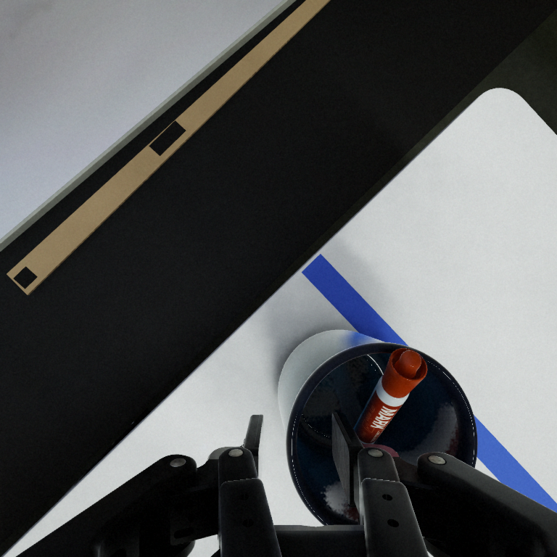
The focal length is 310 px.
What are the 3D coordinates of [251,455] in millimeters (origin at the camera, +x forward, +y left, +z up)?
(106, 9, -61)

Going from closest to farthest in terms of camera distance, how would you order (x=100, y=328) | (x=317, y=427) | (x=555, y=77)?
(x=317, y=427)
(x=100, y=328)
(x=555, y=77)

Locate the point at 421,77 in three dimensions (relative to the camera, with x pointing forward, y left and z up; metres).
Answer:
(1.071, -0.500, 0.699)

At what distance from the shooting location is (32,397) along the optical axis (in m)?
0.914

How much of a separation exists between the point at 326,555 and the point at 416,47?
1413 mm

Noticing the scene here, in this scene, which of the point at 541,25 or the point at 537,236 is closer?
the point at 537,236

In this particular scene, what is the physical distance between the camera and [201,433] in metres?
0.238

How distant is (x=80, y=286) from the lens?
0.942 m

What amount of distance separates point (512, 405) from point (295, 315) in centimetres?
20.0

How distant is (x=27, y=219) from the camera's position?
912 mm

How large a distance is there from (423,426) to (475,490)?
126mm

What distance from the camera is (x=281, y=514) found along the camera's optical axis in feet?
0.786

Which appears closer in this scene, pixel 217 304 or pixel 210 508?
pixel 210 508

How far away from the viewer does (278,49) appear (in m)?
1.024

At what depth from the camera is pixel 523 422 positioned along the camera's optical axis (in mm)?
260

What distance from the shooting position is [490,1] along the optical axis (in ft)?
3.639

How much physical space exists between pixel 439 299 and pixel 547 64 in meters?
1.440
